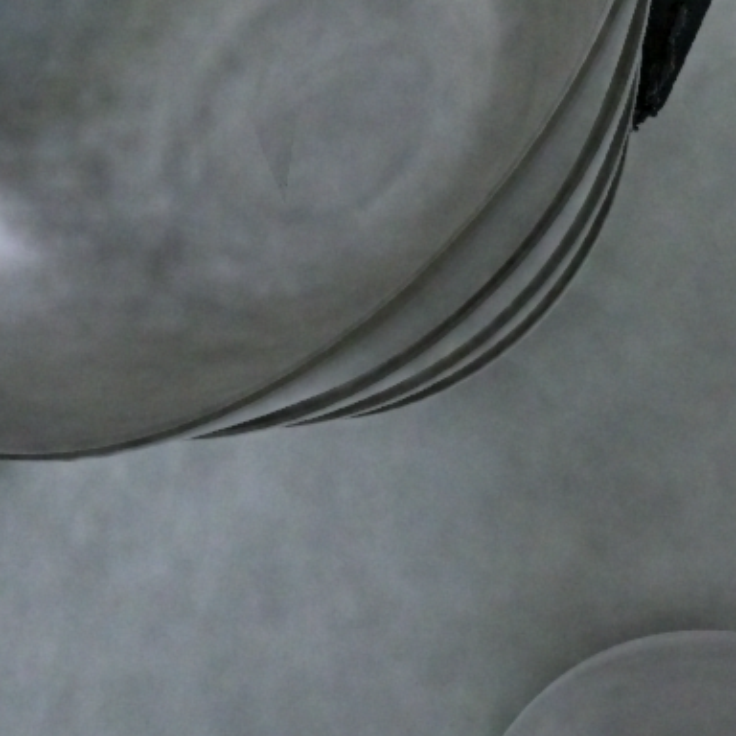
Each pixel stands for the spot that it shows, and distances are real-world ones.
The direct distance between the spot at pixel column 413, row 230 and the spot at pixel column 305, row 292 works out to 22 millimetres.
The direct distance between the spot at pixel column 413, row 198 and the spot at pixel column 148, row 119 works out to 63 millimetres.
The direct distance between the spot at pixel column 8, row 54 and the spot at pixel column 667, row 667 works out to 170 millimetres.
